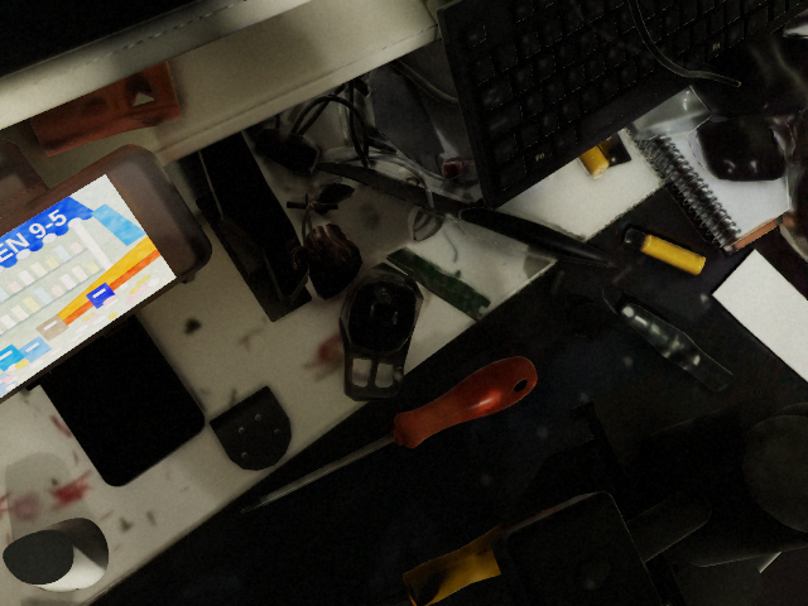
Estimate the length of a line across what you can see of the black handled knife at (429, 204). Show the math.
True span ~ 23.0 cm
Edge pixels: (314, 167), (617, 266)
Span in the image = sqrt((617 - 314)**2 + (266 - 167)**2) = 319 px
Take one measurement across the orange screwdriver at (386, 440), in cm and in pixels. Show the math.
True span ~ 19.8 cm
Edge pixels: (244, 512), (534, 367)
Span in the image = sqrt((534 - 244)**2 + (512 - 367)**2) = 324 px
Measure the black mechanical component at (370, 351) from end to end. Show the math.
True span ~ 9.6 cm
Edge pixels: (359, 401), (391, 266)
Span in the image = sqrt((391 - 359)**2 + (401 - 266)**2) = 139 px
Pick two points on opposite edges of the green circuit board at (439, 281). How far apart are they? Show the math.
True span ~ 7.6 cm
Edge pixels: (393, 252), (484, 310)
Span in the image = sqrt((484 - 393)**2 + (310 - 252)**2) = 108 px
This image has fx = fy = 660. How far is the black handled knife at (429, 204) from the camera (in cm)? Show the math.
Depth = focal length * true span / span in the image = 660 * 23.0 / 319 = 47.6 cm
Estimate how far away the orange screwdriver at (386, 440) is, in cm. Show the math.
Depth = focal length * true span / span in the image = 660 * 19.8 / 324 = 40.3 cm
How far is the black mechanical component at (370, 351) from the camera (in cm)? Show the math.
Depth = focal length * true span / span in the image = 660 * 9.6 / 139 = 45.6 cm
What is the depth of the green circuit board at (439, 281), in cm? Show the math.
Depth = focal length * true span / span in the image = 660 * 7.6 / 108 = 46.4 cm
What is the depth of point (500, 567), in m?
0.224
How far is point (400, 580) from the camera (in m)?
0.398
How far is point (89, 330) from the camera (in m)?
0.330
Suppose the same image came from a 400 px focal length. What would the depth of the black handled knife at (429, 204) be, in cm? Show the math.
Depth = focal length * true span / span in the image = 400 * 23.0 / 319 = 28.8 cm
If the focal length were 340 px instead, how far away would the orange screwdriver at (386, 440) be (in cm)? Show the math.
Depth = focal length * true span / span in the image = 340 * 19.8 / 324 = 20.8 cm
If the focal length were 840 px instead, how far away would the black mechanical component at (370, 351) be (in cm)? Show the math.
Depth = focal length * true span / span in the image = 840 * 9.6 / 139 = 58.0 cm
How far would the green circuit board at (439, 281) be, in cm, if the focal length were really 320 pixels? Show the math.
Depth = focal length * true span / span in the image = 320 * 7.6 / 108 = 22.5 cm
